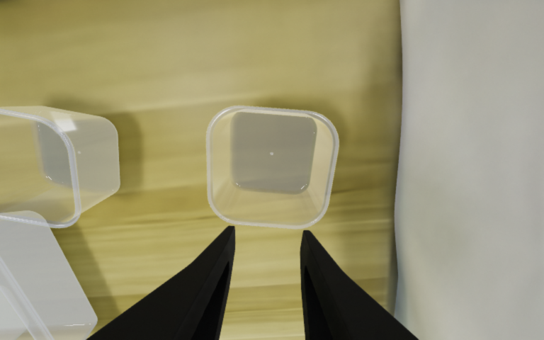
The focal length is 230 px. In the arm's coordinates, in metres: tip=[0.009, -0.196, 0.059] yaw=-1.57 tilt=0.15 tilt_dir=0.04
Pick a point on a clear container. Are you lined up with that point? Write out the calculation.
Clear container: at (286, 148)
Going straight down, the gripper lands at: (272, 160)
Offset right in the picture ≈ 0.012 m
Offset up in the picture ≈ 0.013 m
Picture right, in the arm's axes = (cos(yaw), sin(yaw)) = (cos(-1.57), sin(-1.57)) = (0.001, -1.000)
Picture up, in the arm's axes = (-sin(yaw), cos(yaw)) = (1.000, 0.001)
Move = offset right × picture right + offset up × picture up = 0.012 × (0.001, -1.000) + 0.013 × (1.000, 0.001) = (0.013, -0.012) m
Target = tip + move = (0.009, -0.196) + (0.013, -0.012) = (0.022, -0.208) m
Length of the move = √(0.013² + (-0.012)²) = 0.018 m
Lined up (within 0.02 m)? 0.018 < 0.02, so yes
